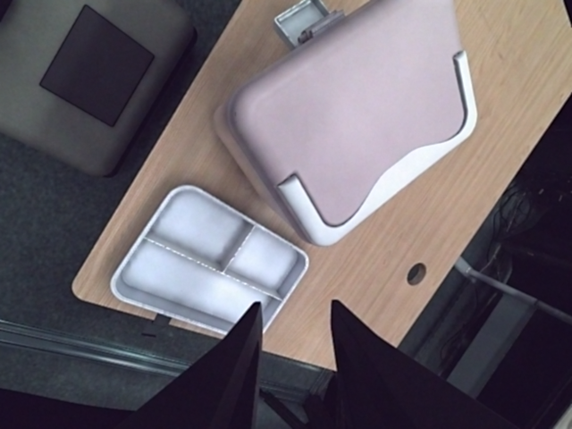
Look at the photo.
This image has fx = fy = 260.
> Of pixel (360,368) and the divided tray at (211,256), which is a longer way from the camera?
divided tray at (211,256)
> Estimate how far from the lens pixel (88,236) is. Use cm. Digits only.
84.4
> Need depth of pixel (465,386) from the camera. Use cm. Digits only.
143.8
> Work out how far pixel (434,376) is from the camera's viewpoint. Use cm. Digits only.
5.6
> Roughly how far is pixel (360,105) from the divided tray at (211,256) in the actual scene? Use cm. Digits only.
26.0
